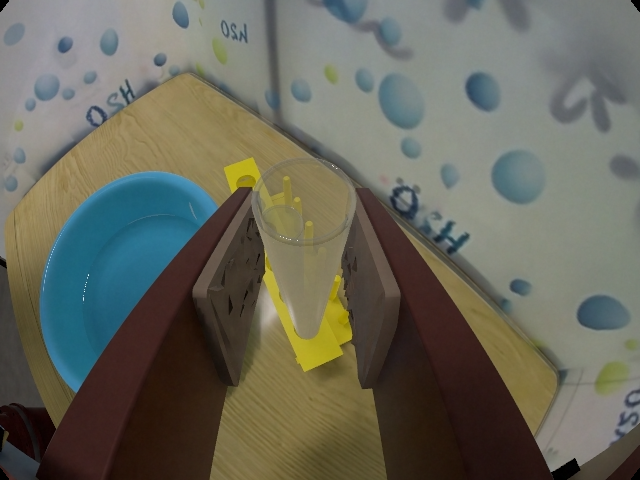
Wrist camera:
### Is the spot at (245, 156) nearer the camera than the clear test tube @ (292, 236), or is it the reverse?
clear test tube @ (292, 236)

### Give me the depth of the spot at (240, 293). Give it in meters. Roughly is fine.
0.05

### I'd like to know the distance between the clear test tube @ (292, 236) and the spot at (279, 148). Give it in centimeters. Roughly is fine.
36

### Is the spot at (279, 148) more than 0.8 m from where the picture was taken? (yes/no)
no

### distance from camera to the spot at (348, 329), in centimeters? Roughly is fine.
29

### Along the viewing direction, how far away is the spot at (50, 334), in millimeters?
182

